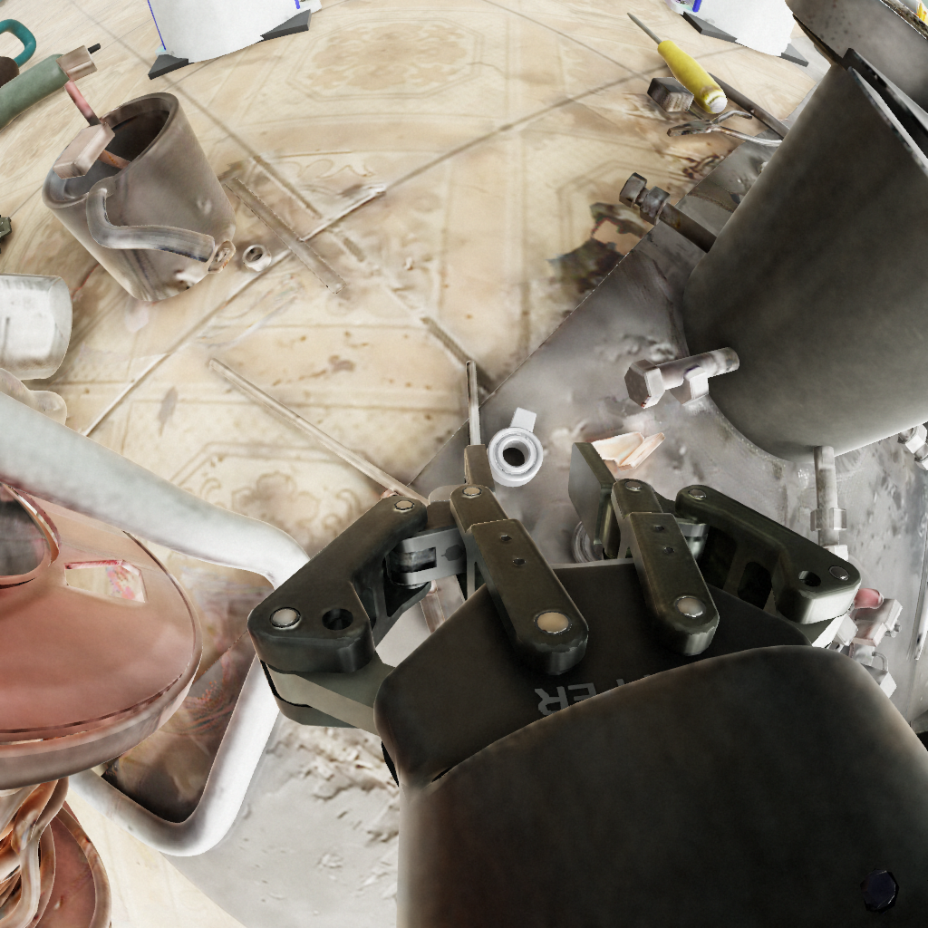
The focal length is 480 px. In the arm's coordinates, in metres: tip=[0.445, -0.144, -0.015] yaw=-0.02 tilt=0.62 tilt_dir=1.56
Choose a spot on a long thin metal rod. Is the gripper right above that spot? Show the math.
Long thin metal rod: at (319, 436)
Where the gripper would land: (520, 477)
Offset right in the image ≈ -0.085 m
Offset up in the image ≈ 0.022 m
Image right, in the arm's axes = (cos(yaw), sin(yaw)) = (cos(-0.02), sin(-0.02)) = (1.000, -0.020)
Image up, in the arm's axes = (-sin(yaw), cos(yaw)) = (0.020, 1.000)
Move = offset right · image right + offset up · image up = -0.085 · (1.000, -0.020) + 0.022 · (0.020, 1.000) = (-0.085, 0.024) m
New position = tip + move = (0.445, -0.144) + (-0.085, 0.024) = (0.360, -0.120) m
Length of the move = √((-0.085)² + 0.024²) = 0.088 m
Lined up (within 0.02 m)? 0.088 ≥ 0.02, so no
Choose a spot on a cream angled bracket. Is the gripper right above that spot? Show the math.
Cream angled bracket: at (624, 449)
Where the gripper would land: (520, 477)
Offset right in the image ≈ 0.050 m
Offset up in the image ≈ 0.013 m
Image right, in the arm's axes = (cos(yaw), sin(yaw)) = (cos(-0.02), sin(-0.02)) = (1.000, -0.020)
Image up, in the arm's axes = (-sin(yaw), cos(yaw)) = (0.020, 1.000)
Move = offset right · image right + offset up · image up = 0.050 · (1.000, -0.020) + 0.013 · (0.020, 1.000) = (0.050, 0.012) m
New position = tip + move = (0.445, -0.144) + (0.050, 0.012) = (0.495, -0.132) m
Length of the move = √(0.050² + 0.012²) = 0.051 m
Lined up (within 0.02 m)? 0.051 ≥ 0.02, so no
